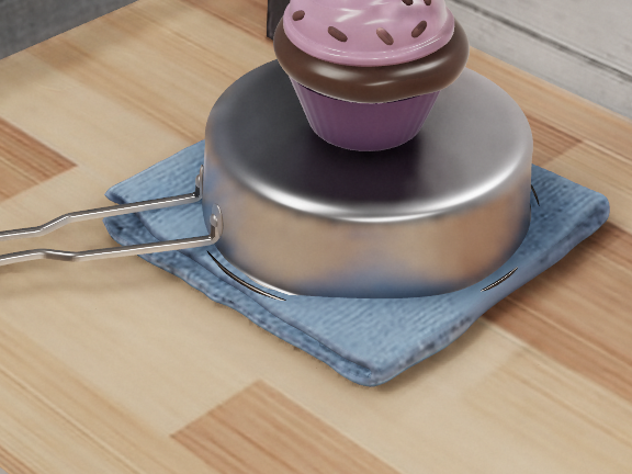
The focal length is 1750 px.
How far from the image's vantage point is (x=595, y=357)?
0.45 metres

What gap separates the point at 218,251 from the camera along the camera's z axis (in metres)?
0.47

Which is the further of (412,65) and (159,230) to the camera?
(159,230)

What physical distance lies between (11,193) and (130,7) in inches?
4.64

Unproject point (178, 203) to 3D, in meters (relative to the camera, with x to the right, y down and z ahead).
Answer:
(-0.038, -0.009, 0.488)

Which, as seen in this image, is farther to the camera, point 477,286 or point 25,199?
point 25,199

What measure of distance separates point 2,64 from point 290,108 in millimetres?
132

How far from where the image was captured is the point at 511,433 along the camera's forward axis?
429mm

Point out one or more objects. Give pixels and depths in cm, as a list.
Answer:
- silver metal pan (363, 218): 44.3 cm
- blue folded cloth (392, 340): 44.3 cm

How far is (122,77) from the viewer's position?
56.5 cm

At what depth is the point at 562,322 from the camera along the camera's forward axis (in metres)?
0.47

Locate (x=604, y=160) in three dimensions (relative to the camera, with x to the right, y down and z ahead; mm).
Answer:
(88, -23, 530)

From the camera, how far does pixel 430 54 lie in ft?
1.46

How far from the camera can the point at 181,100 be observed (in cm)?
55.5

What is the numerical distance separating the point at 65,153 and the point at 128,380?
109 millimetres

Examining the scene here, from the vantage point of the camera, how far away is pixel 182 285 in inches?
18.73

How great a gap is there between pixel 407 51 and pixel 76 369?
0.12 m

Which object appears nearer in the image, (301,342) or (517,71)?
(301,342)
